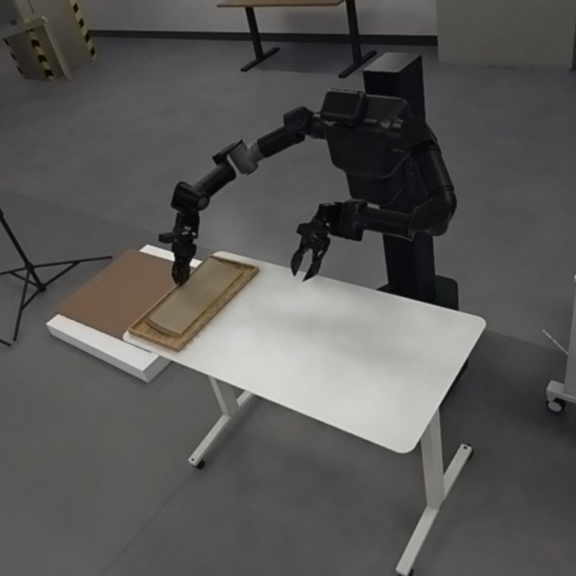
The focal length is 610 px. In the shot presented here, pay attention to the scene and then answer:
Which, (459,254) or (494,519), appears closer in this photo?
(494,519)

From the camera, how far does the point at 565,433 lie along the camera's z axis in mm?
2518

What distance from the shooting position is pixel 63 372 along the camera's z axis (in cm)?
343.9

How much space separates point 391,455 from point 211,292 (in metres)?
1.037

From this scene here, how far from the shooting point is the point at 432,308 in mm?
2100

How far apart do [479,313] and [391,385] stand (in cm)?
146.2

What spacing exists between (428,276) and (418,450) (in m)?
0.752

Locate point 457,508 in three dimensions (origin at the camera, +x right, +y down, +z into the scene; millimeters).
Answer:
(655, 851, 2360)

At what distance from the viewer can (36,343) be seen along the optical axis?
145.42 inches

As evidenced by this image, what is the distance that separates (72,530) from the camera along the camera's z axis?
262.7cm

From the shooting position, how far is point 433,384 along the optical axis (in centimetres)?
183.6

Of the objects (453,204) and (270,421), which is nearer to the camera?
(453,204)

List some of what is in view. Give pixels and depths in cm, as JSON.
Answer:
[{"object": "flat olive-beige rectangle", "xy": [208, 278], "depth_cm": 243.9}, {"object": "white wheeled table", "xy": [565, 391], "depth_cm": 250.9}, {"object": "wooden tray wall", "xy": [221, 305], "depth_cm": 231.4}, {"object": "white box", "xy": [113, 355], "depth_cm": 331.8}]

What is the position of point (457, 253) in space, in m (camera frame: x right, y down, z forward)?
(0.993, -0.202, 3.570)

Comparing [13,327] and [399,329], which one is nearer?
[399,329]

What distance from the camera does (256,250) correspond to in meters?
4.008

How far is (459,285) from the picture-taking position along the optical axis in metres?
3.350

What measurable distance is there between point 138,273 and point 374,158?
2211mm
